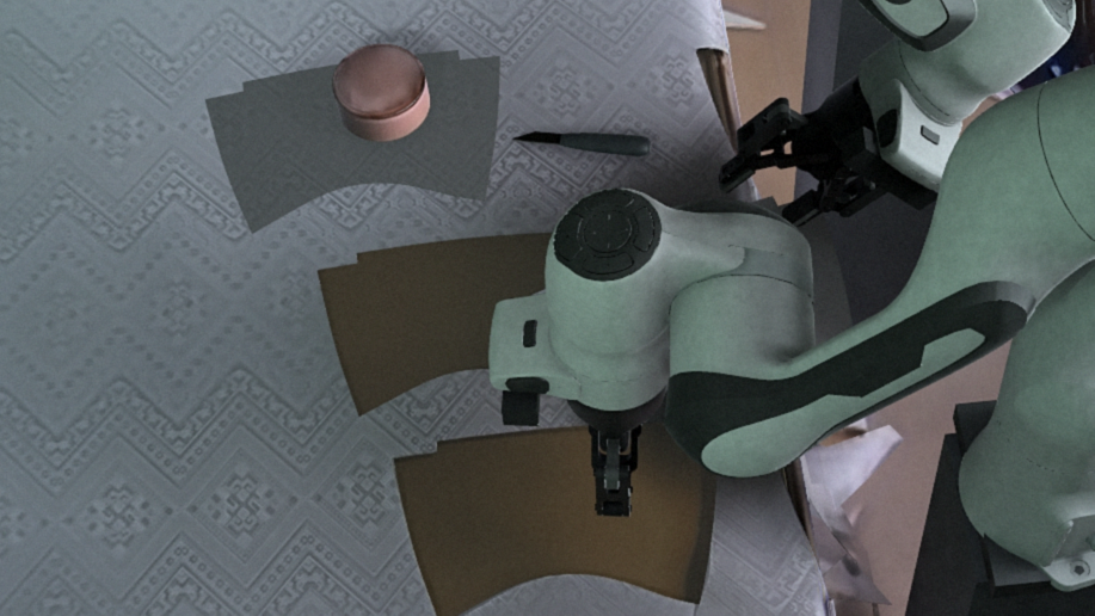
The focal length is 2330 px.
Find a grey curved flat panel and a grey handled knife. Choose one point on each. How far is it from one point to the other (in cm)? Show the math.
Grey curved flat panel: at (272, 128), depth ≈ 225.5 cm
Grey handled knife: at (597, 139), depth ≈ 220.9 cm
Difference across the image ≈ 31.2 cm
Depth difference = 225.5 − 220.9 = 4.6 cm
Distance = √(difference across the image² + depth difference²) = √(31.2² + 4.6²) = 31.5 cm
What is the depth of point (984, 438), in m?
1.931
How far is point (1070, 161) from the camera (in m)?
1.368
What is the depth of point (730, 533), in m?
1.995
